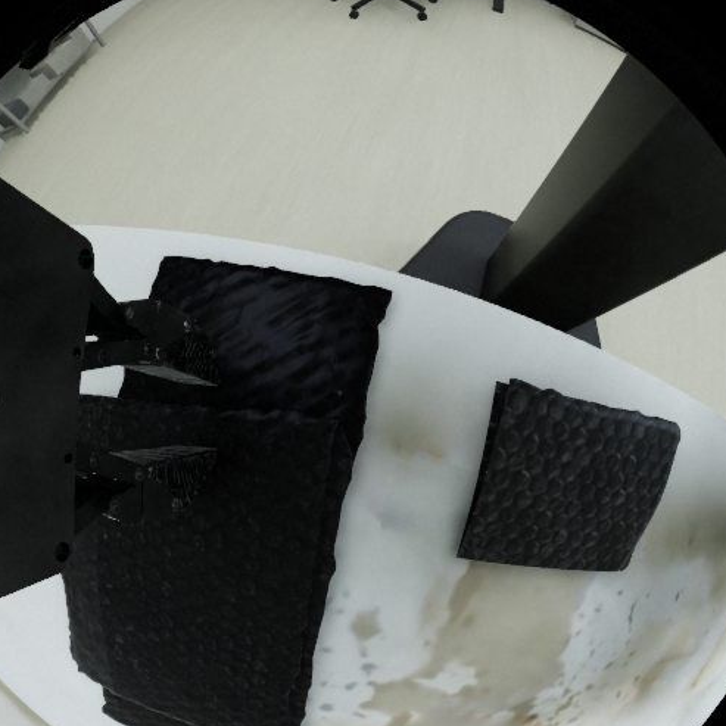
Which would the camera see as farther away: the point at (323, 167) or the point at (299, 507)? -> The point at (323, 167).
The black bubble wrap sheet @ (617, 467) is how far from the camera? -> Around 6.3 inches.
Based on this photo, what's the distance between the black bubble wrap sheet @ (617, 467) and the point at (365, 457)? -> Around 6.0 inches.
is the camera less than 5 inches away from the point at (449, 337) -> No.
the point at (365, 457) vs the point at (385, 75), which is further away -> The point at (385, 75).
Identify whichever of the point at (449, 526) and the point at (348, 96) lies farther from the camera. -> The point at (348, 96).
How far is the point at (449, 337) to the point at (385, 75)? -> Around 61.1 inches.
